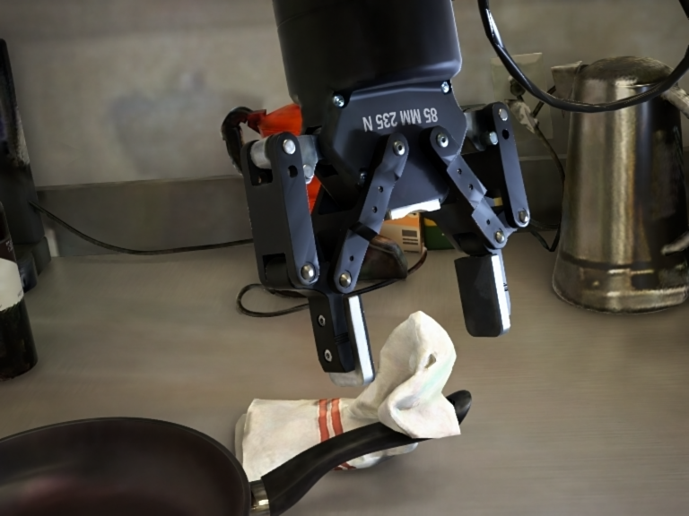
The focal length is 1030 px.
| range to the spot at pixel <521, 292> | 125 centimetres. |
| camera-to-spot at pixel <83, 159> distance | 146 centimetres. |
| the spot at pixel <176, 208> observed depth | 145 centimetres. |
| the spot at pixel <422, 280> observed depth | 131 centimetres. |
